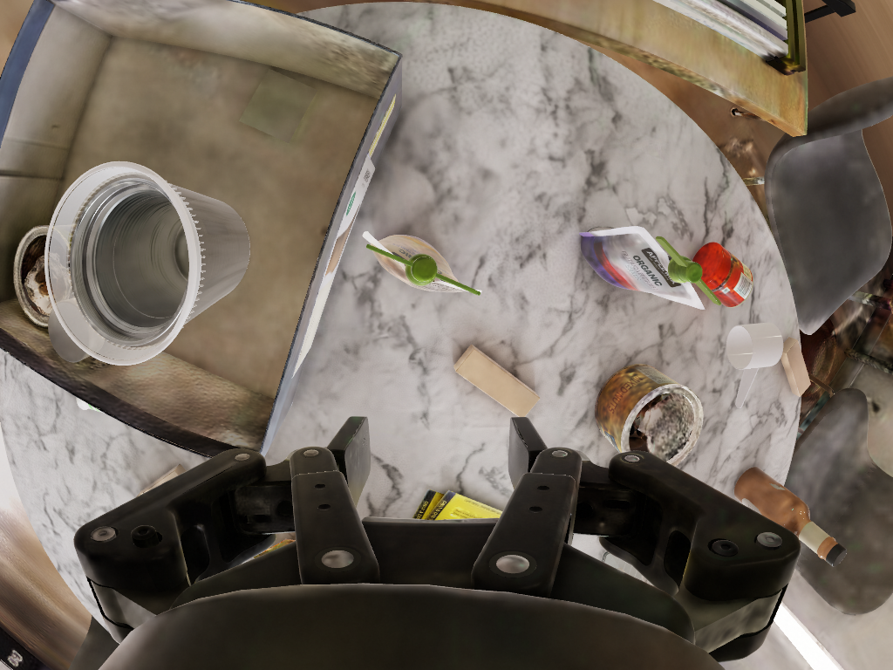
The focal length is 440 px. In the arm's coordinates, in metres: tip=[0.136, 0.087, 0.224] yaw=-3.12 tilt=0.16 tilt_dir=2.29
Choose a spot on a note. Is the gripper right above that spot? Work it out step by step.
Note: pixel (281, 104)
Going straight down, the gripper lands at: (416, 321)
Offset right in the image ≈ -0.109 m
Offset up in the image ≈ 0.181 m
Image right, in the arm's axes = (cos(yaw), sin(yaw)) = (cos(-3.12), sin(-3.12)) = (-1.000, -0.022)
Image up, in the arm's axes = (-sin(yaw), cos(yaw)) = (0.022, -1.000)
Move = offset right × image right + offset up × image up = -0.109 × (-1.000, -0.022) + 0.181 × (0.022, -1.000) = (0.113, -0.179) m
New position = tip + move = (0.136, 0.087) + (0.113, -0.179) = (0.249, -0.092) m
Length of the move = √(0.113² + (-0.179)²) = 0.212 m
Lined up (within 0.02 m)? 0.212 ≥ 0.02, so no
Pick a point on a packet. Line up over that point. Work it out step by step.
Packet: pixel (623, 259)
Going straight down, the gripper lands at: (416, 321)
Offset right in the image ≈ 0.150 m
Offset up in the image ≈ 0.057 m
Image right, in the arm's axes = (cos(yaw), sin(yaw)) = (cos(-3.12), sin(-3.12)) = (-1.000, -0.022)
Image up, in the arm's axes = (-sin(yaw), cos(yaw)) = (0.022, -1.000)
Move = offset right × image right + offset up × image up = 0.150 × (-1.000, -0.022) + 0.057 × (0.022, -1.000) = (-0.149, -0.060) m
New position = tip + move = (0.136, 0.087) + (-0.149, -0.060) = (-0.013, 0.027) m
Length of the move = √((-0.149)² + (-0.060)²) = 0.161 m
Lined up already (within 0.02 m)? 0.161 ≥ 0.02, so no
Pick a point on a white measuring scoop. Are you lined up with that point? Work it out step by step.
White measuring scoop: pixel (747, 350)
Going straight down, the gripper lands at: (416, 321)
Offset right in the image ≈ 0.352 m
Offset up in the image ≈ -0.035 m
Image right, in the arm's axes = (cos(yaw), sin(yaw)) = (cos(-3.12), sin(-3.12)) = (-1.000, -0.022)
Image up, in the arm's axes = (-sin(yaw), cos(yaw)) = (0.022, -1.000)
Move = offset right × image right + offset up × image up = 0.352 × (-1.000, -0.022) + (-0.035) × (0.022, -1.000) = (-0.353, 0.027) m
New position = tip + move = (0.136, 0.087) + (-0.353, 0.027) = (-0.217, 0.114) m
Length of the move = √((-0.353)² + 0.027²) = 0.354 m
Lined up (within 0.02 m)? 0.354 ≥ 0.02, so no
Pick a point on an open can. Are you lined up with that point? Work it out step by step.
Open can: pixel (662, 409)
Going straight down, the gripper lands at: (416, 321)
Offset right in the image ≈ 0.228 m
Offset up in the image ≈ -0.083 m
Image right, in the arm's axes = (cos(yaw), sin(yaw)) = (cos(-3.12), sin(-3.12)) = (-1.000, -0.022)
Image up, in the arm's axes = (-sin(yaw), cos(yaw)) = (0.022, -1.000)
Move = offset right × image right + offset up × image up = 0.228 × (-1.000, -0.022) + (-0.083) × (0.022, -1.000) = (-0.230, 0.078) m
New position = tip + move = (0.136, 0.087) + (-0.230, 0.078) = (-0.094, 0.165) m
Length of the move = √((-0.230)² + 0.078²) = 0.243 m
Lined up (within 0.02 m)? 0.243 ≥ 0.02, so no
